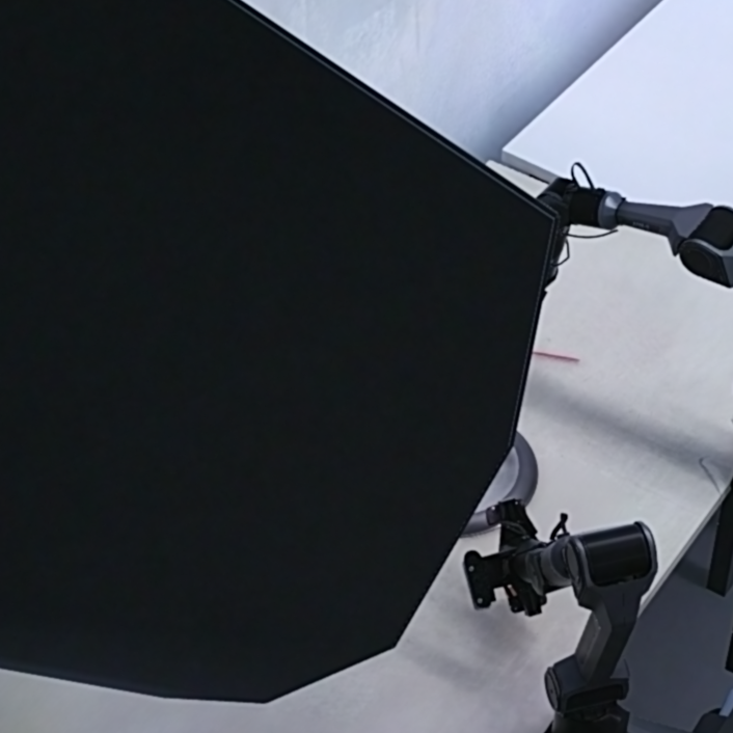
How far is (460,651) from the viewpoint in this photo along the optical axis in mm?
2708

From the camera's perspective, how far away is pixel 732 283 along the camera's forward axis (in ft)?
8.790

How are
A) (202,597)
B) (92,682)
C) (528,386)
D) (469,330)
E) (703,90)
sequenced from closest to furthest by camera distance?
(469,330) < (202,597) < (92,682) < (528,386) < (703,90)

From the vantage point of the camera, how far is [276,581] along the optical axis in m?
1.571

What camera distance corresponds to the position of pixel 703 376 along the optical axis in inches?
120.65

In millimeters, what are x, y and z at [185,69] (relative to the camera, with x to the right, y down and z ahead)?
(-130, -214, 1403)

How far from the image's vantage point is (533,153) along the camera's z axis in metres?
3.437

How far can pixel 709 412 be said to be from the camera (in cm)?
301.1

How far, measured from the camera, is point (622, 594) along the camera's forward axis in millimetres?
2256

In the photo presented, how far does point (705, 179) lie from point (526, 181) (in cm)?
30.8

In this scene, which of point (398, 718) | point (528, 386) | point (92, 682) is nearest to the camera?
point (92, 682)

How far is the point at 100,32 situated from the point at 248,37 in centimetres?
11.3

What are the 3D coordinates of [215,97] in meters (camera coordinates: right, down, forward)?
(-0.108, -0.193, 1.397)

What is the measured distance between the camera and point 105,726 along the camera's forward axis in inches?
103.64

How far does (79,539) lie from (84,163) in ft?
0.934

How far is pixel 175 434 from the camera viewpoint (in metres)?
1.416

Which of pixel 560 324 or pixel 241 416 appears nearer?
pixel 241 416

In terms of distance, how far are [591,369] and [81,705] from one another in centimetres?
97.7

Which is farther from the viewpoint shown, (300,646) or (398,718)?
(398,718)

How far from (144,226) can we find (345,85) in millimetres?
178

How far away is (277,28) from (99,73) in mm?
138

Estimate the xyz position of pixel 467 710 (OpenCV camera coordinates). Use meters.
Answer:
(0.138, 0.470, 2.639)

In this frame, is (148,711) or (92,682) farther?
(148,711)
